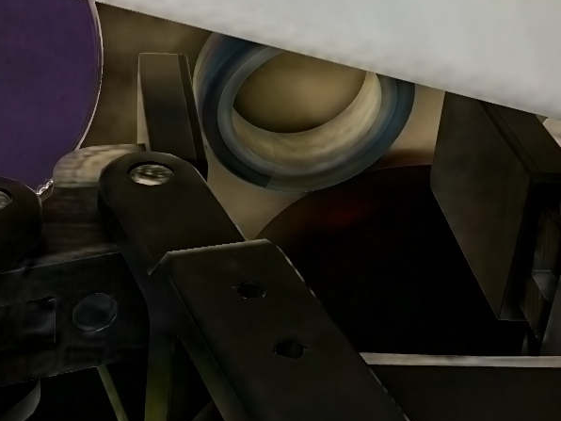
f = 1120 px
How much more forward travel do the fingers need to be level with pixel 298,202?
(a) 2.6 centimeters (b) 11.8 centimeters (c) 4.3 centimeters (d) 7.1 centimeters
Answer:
a
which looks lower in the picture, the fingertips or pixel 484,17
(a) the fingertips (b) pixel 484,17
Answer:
a
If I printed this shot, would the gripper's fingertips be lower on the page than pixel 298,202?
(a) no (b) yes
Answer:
a
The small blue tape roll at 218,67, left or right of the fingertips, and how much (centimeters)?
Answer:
Left: 1.3 centimeters
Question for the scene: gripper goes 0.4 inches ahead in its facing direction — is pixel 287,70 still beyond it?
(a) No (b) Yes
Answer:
b
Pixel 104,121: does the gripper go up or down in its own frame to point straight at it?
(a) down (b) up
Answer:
a
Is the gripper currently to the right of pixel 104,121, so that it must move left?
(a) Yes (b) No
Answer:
a
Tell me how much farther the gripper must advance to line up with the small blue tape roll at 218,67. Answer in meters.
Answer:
0.012 meters
